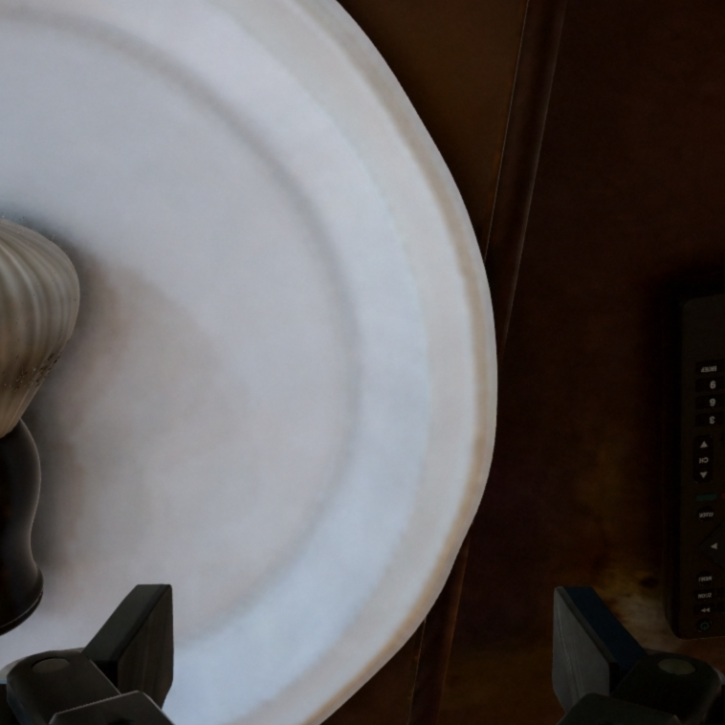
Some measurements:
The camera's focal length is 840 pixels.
what is distance of the surface at x=121, y=379 to the camera
(Unit: inches) No need to be exact. Say it as you would aloud.
Answer: Nine inches.
what is distance of the surface at x=258, y=389 to the camera
(Unit: inches) No need to be exact. Say it as you would aloud.
Answer: Nine inches.
what is distance of the surface at x=23, y=14 to the camera
(Unit: inches) No need to be exact. Say it as you would aloud.
Answer: Eight inches.
